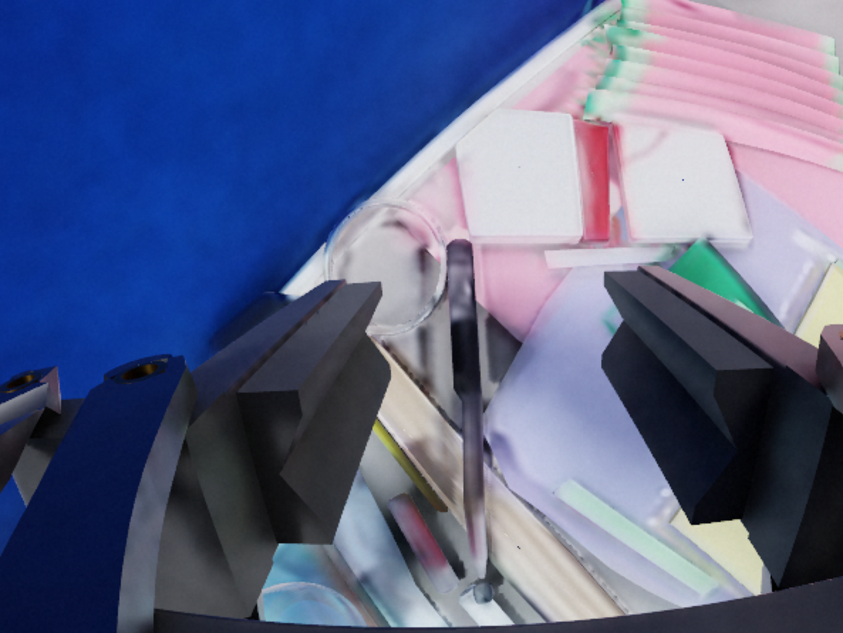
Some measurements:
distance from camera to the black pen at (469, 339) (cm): 20.7
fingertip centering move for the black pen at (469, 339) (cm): left 0.6; down 3.3
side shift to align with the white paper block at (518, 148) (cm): right 1.5
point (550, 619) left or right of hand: right
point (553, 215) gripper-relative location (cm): right 2.8; up 1.3; forward 11.4
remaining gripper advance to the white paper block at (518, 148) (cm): 13.0
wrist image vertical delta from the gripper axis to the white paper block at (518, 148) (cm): up 4.1
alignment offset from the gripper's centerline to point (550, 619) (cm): right 2.7; down 13.7
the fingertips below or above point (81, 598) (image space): above
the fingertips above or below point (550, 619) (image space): above
